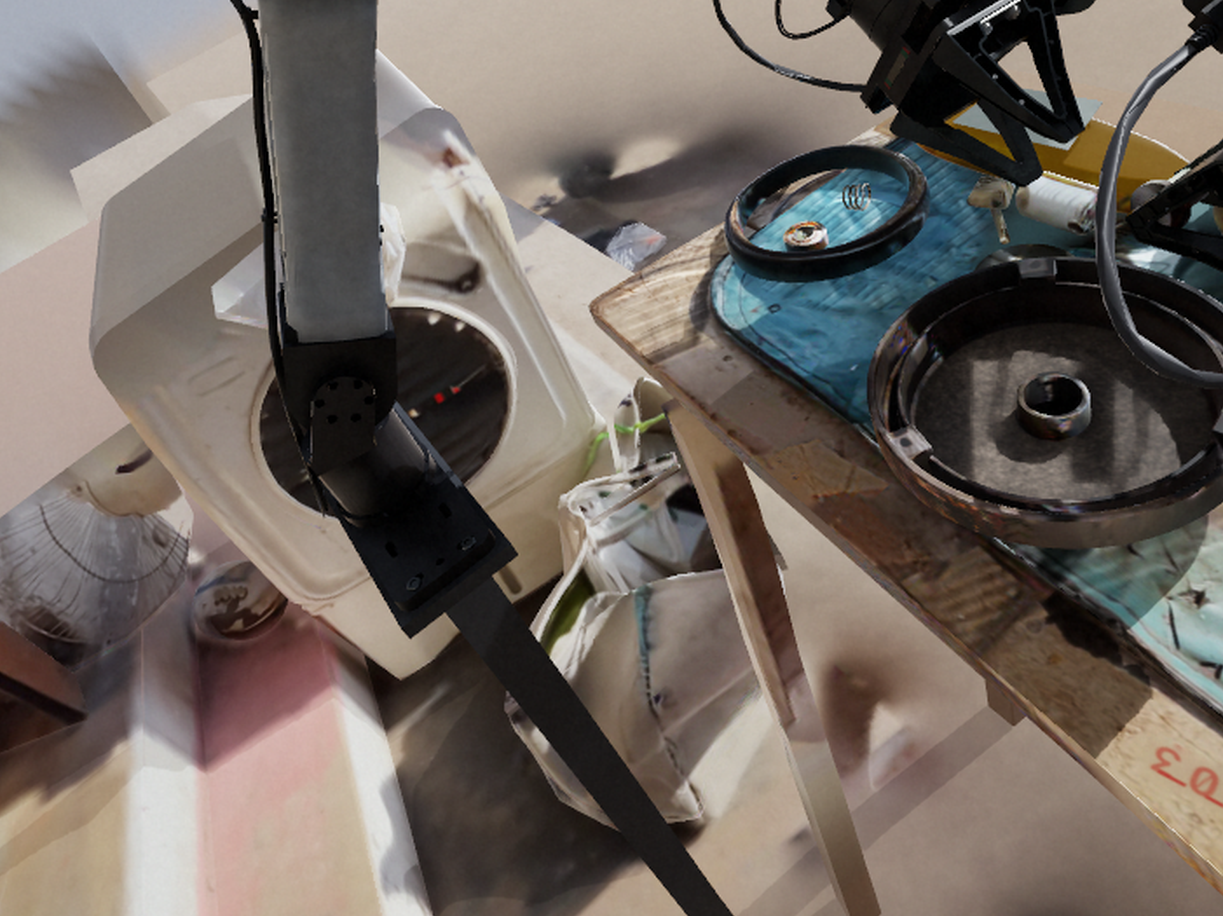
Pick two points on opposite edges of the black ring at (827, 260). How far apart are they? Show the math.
Physical size ≈ 15.6 cm
Edges: (727, 247), (926, 181)
Size in the image = √((926 - 727)² + (247 - 181)²) = 210 px
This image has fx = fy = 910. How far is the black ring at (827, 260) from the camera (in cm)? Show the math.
Depth = focal length · physical size / size in the image = 910 · 15.6 / 210 = 67.6 cm
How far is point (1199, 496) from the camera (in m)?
0.401
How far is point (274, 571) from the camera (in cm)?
135.8
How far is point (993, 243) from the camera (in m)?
0.641
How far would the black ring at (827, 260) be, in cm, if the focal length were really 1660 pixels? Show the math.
Depth = focal length · physical size / size in the image = 1660 · 15.6 / 210 = 123.3 cm
